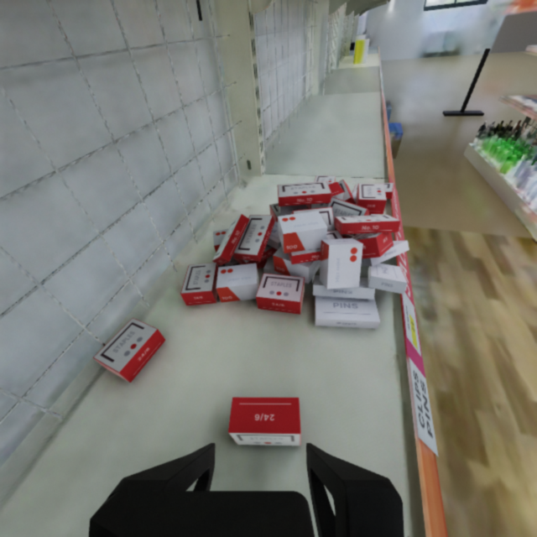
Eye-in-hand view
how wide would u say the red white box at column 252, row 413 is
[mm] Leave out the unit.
53
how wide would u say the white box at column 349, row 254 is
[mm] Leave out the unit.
43
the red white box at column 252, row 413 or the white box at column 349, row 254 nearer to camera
red white box
